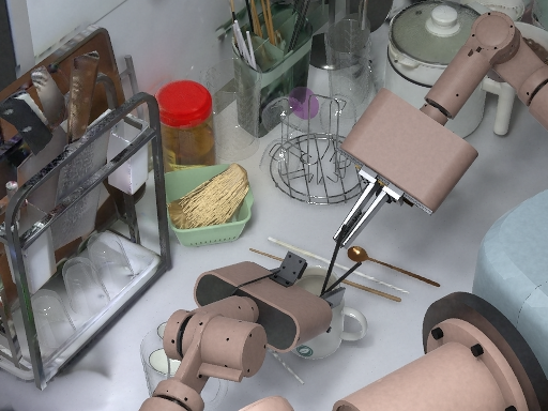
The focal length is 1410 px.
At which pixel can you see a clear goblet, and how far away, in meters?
[280,162], 2.102 meters

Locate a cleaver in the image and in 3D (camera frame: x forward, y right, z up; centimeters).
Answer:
(78, 105), at (167.5, -23.2, 11.9)

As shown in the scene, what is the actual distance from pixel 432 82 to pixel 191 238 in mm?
440

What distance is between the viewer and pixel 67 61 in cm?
185.2

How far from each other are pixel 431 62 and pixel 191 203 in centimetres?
41.9

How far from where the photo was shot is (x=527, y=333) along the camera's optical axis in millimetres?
1178

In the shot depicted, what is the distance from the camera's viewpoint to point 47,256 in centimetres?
175.8

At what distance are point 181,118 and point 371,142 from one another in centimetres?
37.4

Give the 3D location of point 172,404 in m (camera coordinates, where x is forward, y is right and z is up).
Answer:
(1.488, -0.107, -0.210)

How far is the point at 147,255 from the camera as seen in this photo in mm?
2033

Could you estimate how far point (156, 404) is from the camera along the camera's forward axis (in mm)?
1490

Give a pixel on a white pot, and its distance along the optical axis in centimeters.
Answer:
(425, 74), 212.7 centimeters

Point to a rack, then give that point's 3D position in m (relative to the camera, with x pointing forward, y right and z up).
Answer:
(35, 257), at (1.733, -0.293, -0.064)

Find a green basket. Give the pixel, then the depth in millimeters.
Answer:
(226, 236), 2055 millimeters

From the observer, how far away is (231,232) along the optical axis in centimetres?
204.9

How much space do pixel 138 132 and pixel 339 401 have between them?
77.5 cm

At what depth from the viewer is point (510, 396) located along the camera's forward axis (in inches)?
45.77

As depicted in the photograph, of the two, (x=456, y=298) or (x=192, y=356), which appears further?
(x=192, y=356)

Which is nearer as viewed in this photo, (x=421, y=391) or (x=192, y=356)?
(x=421, y=391)

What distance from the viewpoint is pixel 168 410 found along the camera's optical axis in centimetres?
148.4

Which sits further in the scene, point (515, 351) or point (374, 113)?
point (374, 113)

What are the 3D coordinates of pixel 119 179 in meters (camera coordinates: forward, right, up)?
(1.882, -0.207, 0.035)
